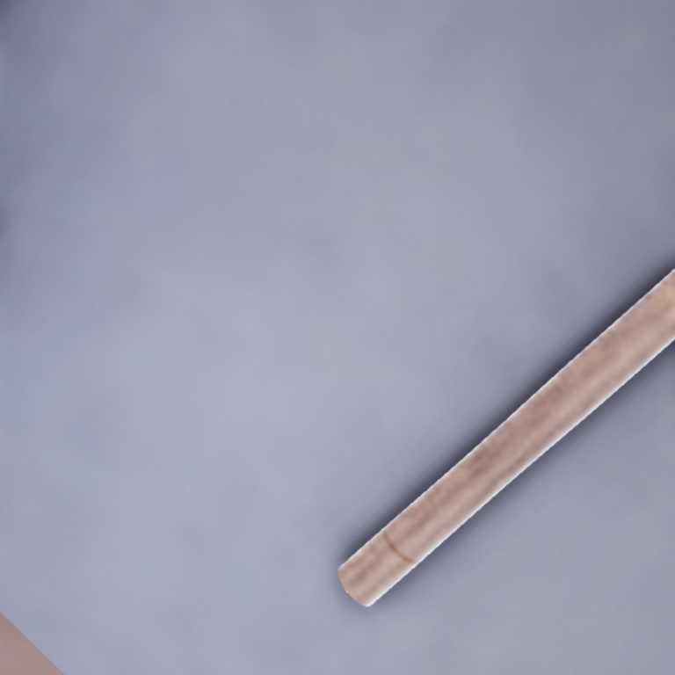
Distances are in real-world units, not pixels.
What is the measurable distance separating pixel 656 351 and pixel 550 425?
4.9cm

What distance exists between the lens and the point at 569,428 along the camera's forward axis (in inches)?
12.34

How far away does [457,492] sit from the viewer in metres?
0.32

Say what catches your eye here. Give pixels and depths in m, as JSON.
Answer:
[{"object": "cane stick", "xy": [426, 530], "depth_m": 0.323}]

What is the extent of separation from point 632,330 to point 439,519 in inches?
4.22

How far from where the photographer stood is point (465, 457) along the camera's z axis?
0.33 metres

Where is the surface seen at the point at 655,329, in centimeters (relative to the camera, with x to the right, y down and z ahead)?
(12.1, -0.3, 30.0)

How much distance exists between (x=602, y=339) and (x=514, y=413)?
0.149 feet

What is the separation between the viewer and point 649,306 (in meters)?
0.30

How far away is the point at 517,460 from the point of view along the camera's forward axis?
1.033 feet

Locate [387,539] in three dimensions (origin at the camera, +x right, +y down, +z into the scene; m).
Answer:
(0.021, 0.084, 0.330)

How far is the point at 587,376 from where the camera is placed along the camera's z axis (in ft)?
1.01

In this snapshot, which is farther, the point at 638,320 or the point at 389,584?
the point at 389,584

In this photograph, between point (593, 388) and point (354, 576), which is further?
point (354, 576)

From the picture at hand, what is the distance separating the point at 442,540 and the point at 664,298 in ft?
0.43

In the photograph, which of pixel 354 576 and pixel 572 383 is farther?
pixel 354 576

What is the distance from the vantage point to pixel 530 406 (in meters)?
0.32

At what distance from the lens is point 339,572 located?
0.34 m
